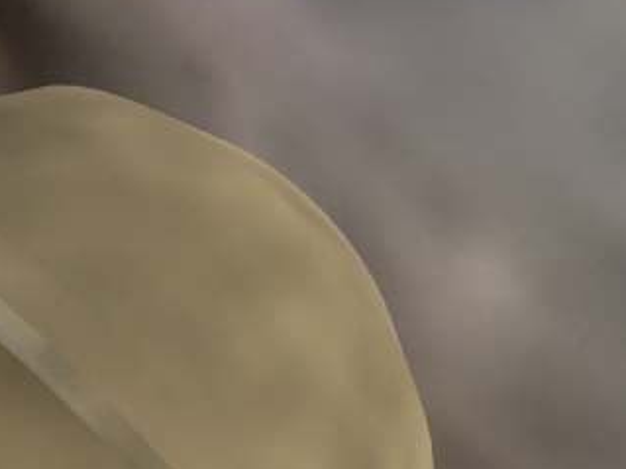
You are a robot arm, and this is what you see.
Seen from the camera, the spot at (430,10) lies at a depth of 101mm.
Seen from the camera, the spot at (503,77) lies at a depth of 100mm.
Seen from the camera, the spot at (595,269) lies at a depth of 107mm.
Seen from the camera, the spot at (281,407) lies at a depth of 98mm.
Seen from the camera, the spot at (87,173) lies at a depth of 105mm.
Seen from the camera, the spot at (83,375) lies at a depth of 83mm.
